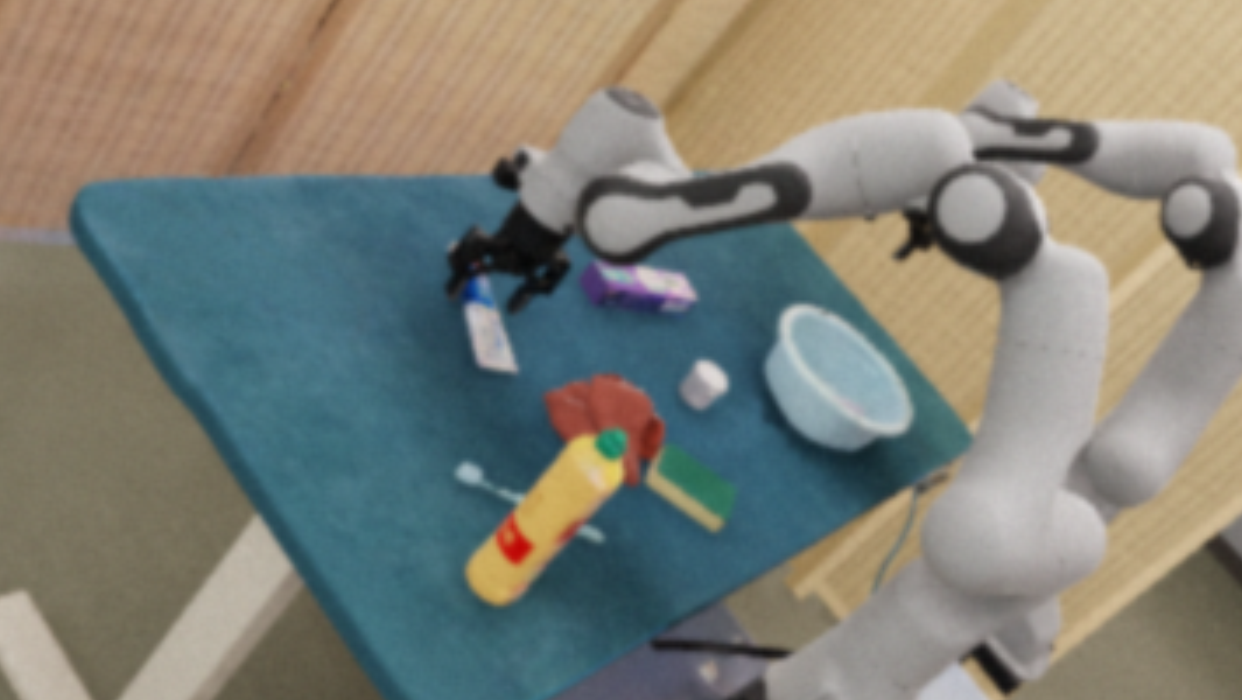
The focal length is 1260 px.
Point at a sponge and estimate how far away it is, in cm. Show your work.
Location: (683, 474)
Edges: (652, 458), (730, 514)
Size in pixels = √((730 − 652)² + (514 − 458)²) = 96 px
True size ≈ 12.1 cm
Depth = focal length × true size / size in pixels = 1260 × 12.1 / 96 = 158.8 cm
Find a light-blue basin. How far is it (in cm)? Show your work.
Location: (802, 386)
Edges: (780, 332), (885, 437)
Size in pixels = √((885 − 780)² + (437 − 332)²) = 148 px
True size ≈ 21.8 cm
Depth = focal length × true size / size in pixels = 1260 × 21.8 / 148 = 185.6 cm
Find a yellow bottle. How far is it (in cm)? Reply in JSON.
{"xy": [586, 474], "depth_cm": 117.2}
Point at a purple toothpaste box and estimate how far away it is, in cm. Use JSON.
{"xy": [662, 288], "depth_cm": 185.0}
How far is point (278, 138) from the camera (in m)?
2.300
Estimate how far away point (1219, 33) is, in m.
2.408
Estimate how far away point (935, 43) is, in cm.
261.5
